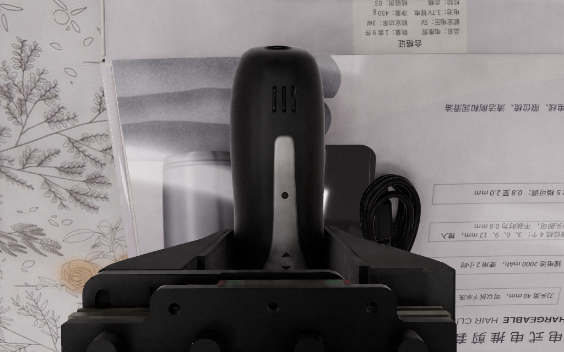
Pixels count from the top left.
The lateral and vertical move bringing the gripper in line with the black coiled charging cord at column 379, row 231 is 1.8 inches to the right and 0.3 inches up.
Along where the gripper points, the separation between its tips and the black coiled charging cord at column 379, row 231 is 1.5 inches.
